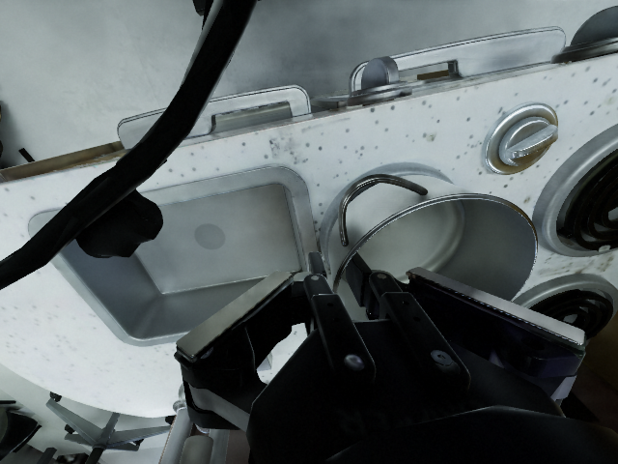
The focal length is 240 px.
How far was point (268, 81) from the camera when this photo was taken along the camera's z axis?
25.06 inches

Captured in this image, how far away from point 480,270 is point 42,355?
492mm

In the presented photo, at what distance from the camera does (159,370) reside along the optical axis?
30.9 cm

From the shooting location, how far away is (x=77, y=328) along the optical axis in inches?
10.15

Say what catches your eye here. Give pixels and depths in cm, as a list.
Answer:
- stove knob [531,146]: 18.3 cm
- desk chair [98,441]: 116.7 cm

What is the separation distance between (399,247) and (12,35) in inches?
39.20

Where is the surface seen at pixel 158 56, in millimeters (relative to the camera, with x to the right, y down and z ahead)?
(-389, -450, 583)

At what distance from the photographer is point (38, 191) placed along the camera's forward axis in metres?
0.18

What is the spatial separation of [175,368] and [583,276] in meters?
0.50

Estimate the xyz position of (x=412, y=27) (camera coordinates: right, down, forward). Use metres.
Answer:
(0.257, -0.516, 0.615)

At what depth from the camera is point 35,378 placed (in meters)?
0.29

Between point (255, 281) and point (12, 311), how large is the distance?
264 millimetres

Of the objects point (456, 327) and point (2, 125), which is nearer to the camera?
point (456, 327)

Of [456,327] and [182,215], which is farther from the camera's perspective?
[182,215]

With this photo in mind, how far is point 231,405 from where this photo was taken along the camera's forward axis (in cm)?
6.7

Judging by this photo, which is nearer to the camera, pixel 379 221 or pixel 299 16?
pixel 379 221

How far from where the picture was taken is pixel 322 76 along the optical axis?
64.5 centimetres

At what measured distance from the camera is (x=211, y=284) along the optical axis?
0.33 metres
